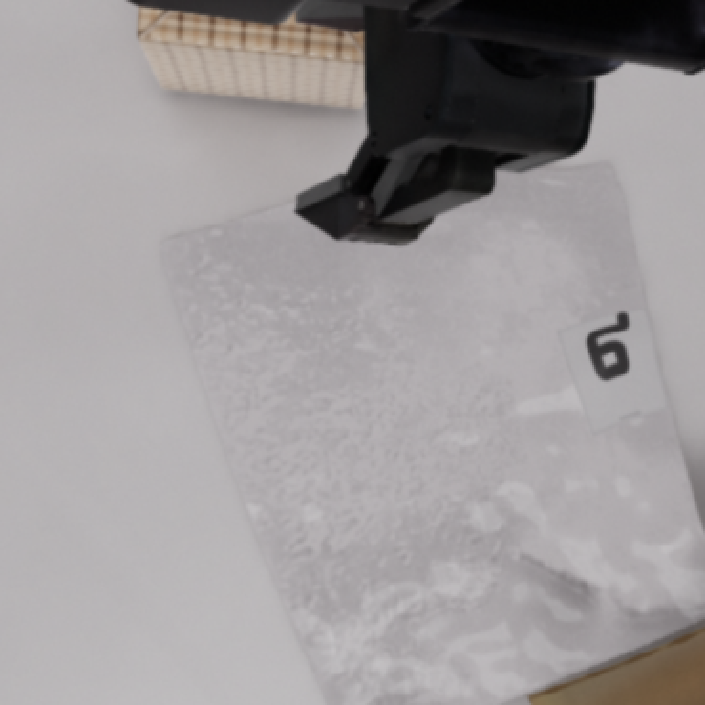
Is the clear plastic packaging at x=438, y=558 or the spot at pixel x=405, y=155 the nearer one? the spot at pixel x=405, y=155
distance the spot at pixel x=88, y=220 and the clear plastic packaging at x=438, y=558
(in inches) 9.2 in
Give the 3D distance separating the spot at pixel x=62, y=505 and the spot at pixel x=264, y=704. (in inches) 5.3 in
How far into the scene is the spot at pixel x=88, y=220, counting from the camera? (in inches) 28.3 in
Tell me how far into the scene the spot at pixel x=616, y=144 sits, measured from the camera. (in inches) 28.5 in
